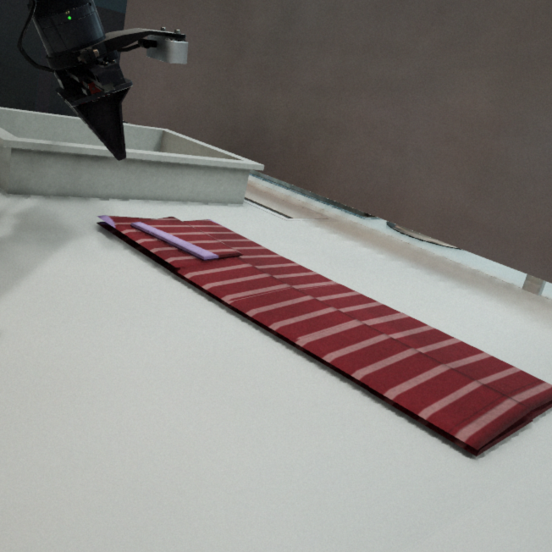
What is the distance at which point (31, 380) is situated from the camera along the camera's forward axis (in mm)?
329

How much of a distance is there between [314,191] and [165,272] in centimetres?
51.7

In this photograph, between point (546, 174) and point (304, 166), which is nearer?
point (546, 174)

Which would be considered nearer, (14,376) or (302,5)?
(14,376)

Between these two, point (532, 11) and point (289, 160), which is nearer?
point (532, 11)

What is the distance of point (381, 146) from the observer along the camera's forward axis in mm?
914

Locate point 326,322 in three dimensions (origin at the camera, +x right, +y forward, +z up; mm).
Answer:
(40, 480, -37)

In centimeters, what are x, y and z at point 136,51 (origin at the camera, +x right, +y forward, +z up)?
(-32.2, 138.9, 51.9)

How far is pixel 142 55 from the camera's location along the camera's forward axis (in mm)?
1372

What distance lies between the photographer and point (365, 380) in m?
0.40

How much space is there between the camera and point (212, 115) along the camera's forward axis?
3.939 ft

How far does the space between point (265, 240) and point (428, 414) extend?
1.292ft

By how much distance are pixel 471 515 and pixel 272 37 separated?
942mm

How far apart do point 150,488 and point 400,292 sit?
42.8cm

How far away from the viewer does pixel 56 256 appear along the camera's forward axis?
525 millimetres

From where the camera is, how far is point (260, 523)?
0.26m

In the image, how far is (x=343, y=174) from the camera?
97.0 centimetres

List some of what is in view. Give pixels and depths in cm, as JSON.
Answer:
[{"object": "hatch cover", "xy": [265, 197], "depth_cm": 100.4}, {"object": "tub", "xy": [179, 160], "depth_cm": 79.6}]
